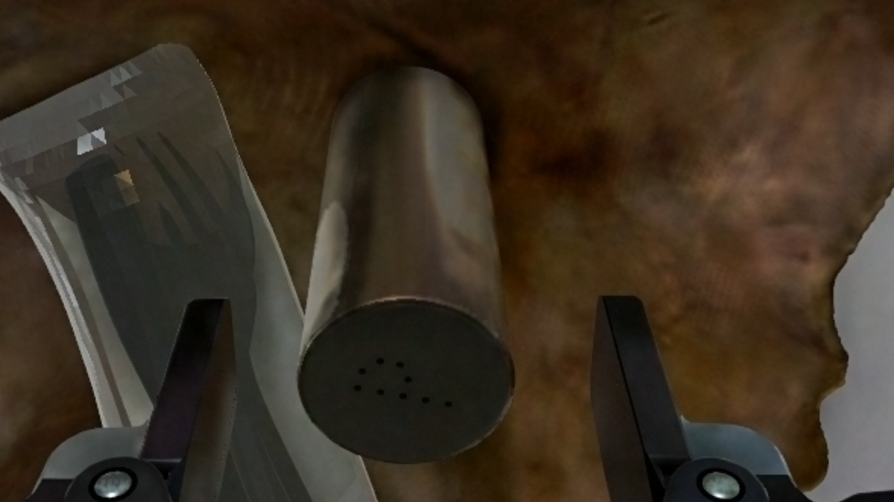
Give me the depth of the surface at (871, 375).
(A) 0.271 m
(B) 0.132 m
A
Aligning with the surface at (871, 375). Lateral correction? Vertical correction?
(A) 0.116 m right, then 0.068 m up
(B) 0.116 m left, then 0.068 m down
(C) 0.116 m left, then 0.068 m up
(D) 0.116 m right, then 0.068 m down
D
